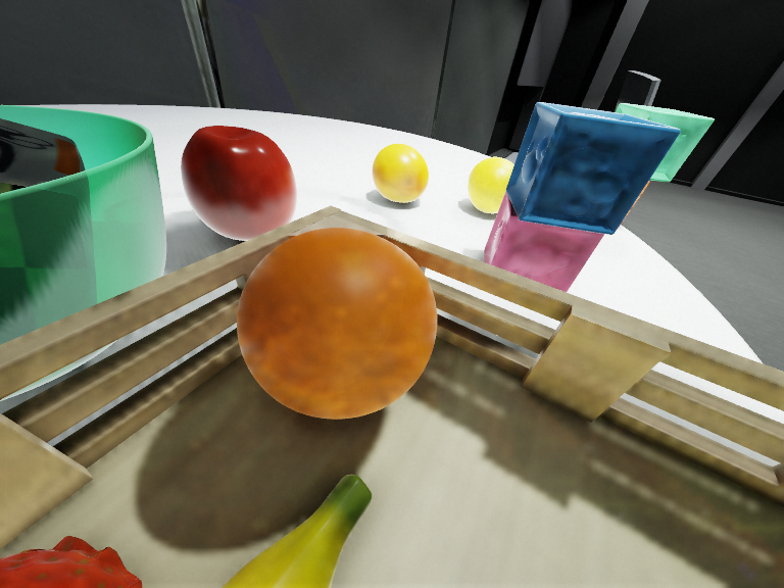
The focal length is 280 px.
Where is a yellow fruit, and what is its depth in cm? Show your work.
Position in the image: (400, 179)
Endpoints: (371, 172), (428, 172)
Span in pixels = 428 - 371 = 57 px
Real span ≈ 5.8 cm
Distance = focal length * real span / span in pixels = 280 * 5.8 / 57 = 28.5 cm
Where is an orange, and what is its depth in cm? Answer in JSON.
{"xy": [313, 304], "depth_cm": 7.7}
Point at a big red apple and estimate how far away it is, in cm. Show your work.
Position in the image: (247, 170)
Endpoints: (187, 199), (286, 158)
Span in pixels = sqrt((286 - 187)^2 + (199 - 158)^2) = 107 px
Real span ≈ 7.2 cm
Distance = focal length * real span / span in pixels = 280 * 7.2 / 107 = 18.8 cm
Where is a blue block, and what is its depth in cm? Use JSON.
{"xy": [567, 152], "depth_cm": 14.4}
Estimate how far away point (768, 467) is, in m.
0.107
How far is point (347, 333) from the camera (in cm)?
7.7
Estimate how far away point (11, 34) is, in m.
0.523
